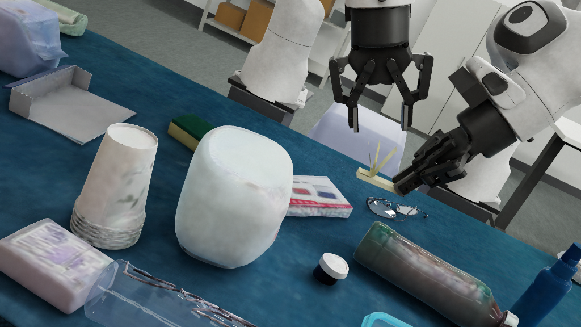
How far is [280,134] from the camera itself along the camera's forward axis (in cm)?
99.8

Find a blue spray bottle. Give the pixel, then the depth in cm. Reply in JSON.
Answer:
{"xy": [529, 305], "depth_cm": 68.7}

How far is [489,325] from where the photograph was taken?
638mm

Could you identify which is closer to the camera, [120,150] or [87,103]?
[120,150]

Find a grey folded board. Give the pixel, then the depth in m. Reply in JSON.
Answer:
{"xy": [64, 107], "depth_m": 0.750}

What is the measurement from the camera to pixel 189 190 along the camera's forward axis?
1.714 feet

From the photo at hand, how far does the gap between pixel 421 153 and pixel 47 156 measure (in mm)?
515

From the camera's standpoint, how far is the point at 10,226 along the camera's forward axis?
1.657ft

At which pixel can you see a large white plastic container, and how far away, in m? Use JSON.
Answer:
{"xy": [217, 200], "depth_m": 0.504}

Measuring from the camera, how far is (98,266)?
459 mm

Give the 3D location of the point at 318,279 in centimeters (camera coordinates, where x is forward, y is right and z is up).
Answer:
(62.3, 3.4, -14.4)

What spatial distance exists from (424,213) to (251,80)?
0.494m

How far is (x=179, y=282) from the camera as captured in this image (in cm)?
52.9

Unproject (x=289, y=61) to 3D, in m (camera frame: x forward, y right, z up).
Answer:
(1.116, -0.002, 0.227)

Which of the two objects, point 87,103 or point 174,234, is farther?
point 87,103

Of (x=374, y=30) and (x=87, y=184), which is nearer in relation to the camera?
(x=87, y=184)

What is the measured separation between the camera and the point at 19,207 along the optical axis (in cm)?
53.3

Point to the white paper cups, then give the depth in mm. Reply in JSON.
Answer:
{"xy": [118, 218], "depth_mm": 514}

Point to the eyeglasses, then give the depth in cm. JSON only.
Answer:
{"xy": [372, 204], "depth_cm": 87.8}

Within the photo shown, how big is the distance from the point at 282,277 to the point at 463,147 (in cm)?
29.6

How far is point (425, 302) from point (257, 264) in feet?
0.762

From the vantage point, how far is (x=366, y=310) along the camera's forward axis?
2.013 feet
